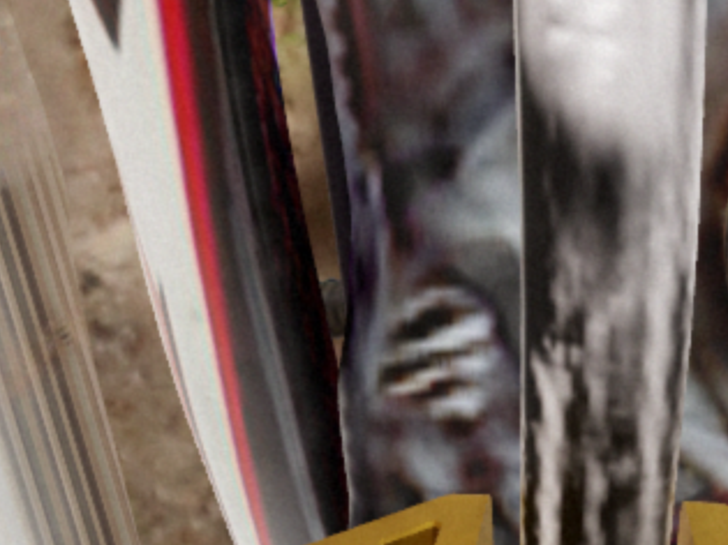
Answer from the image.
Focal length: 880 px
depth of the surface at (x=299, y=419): 15.3cm
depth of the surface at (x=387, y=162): 13.3cm
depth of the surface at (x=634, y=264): 6.8cm
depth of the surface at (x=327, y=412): 15.6cm
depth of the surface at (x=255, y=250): 14.1cm
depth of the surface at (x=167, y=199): 15.6cm
